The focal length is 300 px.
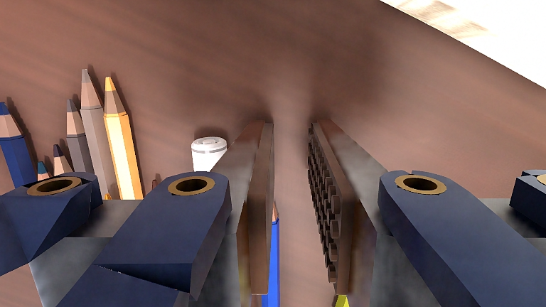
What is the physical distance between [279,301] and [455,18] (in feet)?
0.372

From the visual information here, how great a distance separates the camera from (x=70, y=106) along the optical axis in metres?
0.096

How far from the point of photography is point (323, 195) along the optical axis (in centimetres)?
6.3

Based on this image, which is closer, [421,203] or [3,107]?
[421,203]

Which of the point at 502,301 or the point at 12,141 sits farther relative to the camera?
the point at 12,141

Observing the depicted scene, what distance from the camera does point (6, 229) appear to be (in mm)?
33

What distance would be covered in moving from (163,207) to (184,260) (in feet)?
0.034

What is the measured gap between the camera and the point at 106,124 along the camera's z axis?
96mm

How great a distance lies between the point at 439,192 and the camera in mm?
36

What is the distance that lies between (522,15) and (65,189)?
0.086 m

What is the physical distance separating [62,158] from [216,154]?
0.055 metres

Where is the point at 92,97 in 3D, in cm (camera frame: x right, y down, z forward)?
(-5.7, -1.7, 9.4)

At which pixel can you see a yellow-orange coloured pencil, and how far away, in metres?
(123,158), 0.100 metres

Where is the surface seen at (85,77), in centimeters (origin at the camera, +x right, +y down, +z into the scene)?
(-5.8, -2.3, 9.3)

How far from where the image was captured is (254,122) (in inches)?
3.74

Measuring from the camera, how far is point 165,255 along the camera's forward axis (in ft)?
0.085

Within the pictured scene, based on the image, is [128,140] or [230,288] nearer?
[230,288]

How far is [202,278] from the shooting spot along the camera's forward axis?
2.8cm

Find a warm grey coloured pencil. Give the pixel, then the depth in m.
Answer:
(97, 131), 0.097 m
